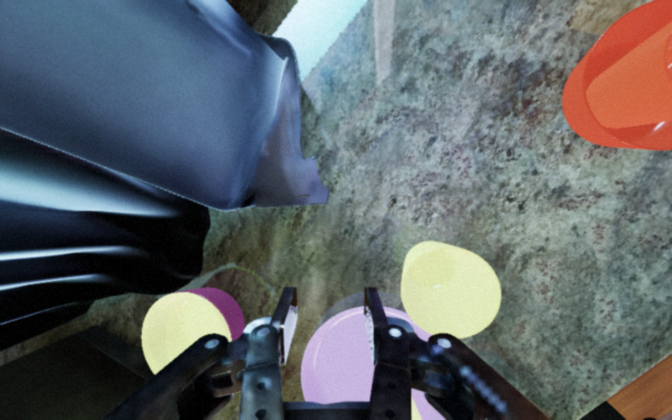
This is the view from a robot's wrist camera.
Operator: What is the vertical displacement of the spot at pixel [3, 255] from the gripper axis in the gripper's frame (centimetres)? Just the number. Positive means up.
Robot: 0.4
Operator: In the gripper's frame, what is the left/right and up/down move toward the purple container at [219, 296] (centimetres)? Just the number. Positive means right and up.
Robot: [-14.4, -8.1]
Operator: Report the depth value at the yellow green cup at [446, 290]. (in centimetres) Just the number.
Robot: 26.6
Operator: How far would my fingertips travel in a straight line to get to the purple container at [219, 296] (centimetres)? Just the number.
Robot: 21.7
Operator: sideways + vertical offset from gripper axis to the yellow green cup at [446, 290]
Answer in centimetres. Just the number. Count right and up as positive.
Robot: [12.3, -5.4]
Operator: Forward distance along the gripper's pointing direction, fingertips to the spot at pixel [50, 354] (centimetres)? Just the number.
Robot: 13.4
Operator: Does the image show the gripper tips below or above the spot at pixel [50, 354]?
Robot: above
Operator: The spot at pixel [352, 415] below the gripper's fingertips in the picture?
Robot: yes
